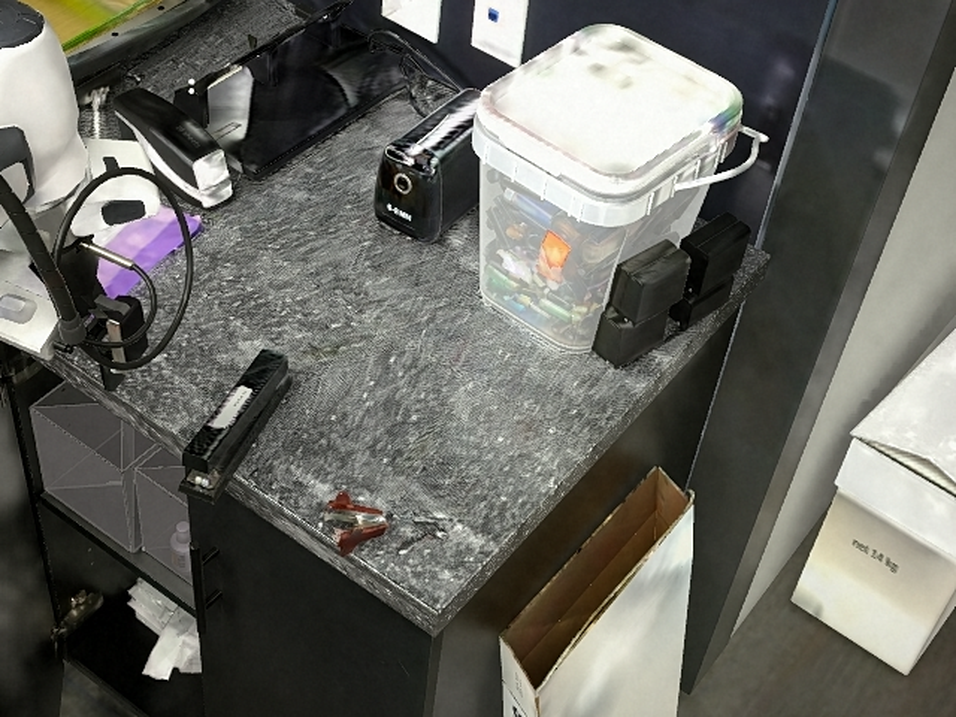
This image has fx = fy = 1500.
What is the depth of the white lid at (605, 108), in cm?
148.5
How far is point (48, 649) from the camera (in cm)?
195.6
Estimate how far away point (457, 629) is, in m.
1.438
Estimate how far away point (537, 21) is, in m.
1.691
